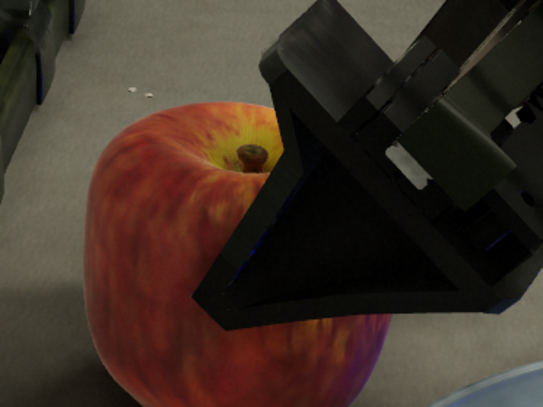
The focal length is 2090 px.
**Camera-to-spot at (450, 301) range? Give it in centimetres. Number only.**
36.5

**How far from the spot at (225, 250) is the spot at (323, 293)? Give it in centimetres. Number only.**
2.2

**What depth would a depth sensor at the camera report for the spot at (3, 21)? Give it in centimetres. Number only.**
59.2

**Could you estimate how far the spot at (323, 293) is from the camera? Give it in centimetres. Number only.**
39.4

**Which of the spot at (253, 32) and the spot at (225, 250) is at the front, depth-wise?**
spot at (225, 250)

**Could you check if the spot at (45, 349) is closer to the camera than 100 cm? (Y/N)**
Y.

